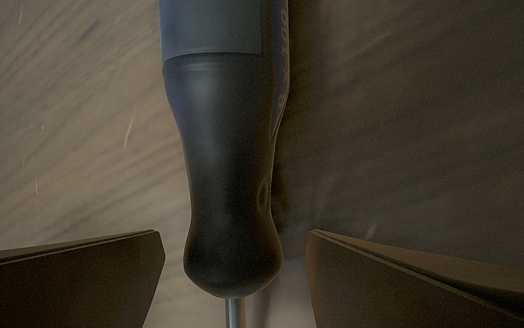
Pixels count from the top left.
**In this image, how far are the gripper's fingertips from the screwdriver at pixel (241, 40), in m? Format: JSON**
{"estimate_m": 0.054}

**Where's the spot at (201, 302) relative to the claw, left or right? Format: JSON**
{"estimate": "left"}

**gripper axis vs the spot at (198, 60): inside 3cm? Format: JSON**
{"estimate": false}

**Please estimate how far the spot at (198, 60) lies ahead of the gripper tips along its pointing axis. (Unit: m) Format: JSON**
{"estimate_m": 0.008}

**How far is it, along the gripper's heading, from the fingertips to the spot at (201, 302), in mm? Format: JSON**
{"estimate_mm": 5}

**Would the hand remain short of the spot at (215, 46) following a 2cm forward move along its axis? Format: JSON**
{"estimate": false}

